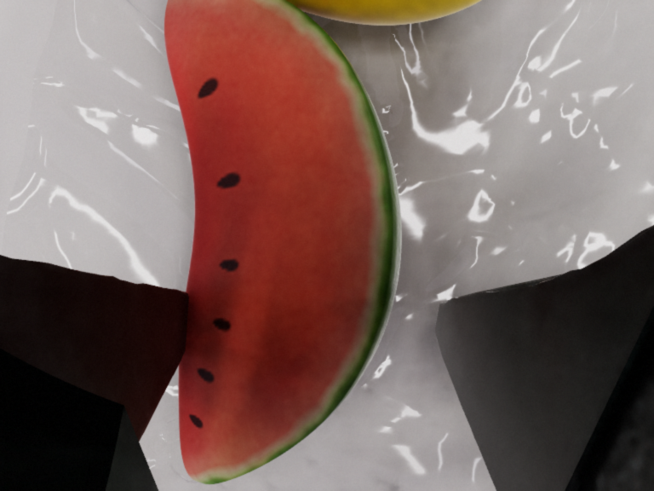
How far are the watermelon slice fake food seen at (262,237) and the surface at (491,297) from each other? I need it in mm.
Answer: 57 mm
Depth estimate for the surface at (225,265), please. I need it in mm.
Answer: 106 mm
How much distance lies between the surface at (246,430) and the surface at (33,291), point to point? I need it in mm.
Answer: 64 mm
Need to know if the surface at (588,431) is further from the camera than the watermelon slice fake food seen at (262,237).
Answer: no
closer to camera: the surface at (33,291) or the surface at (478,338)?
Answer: the surface at (33,291)
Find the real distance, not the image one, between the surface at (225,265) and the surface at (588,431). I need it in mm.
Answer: 86 mm
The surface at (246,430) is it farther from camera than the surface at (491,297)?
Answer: yes
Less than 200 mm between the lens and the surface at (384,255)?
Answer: yes
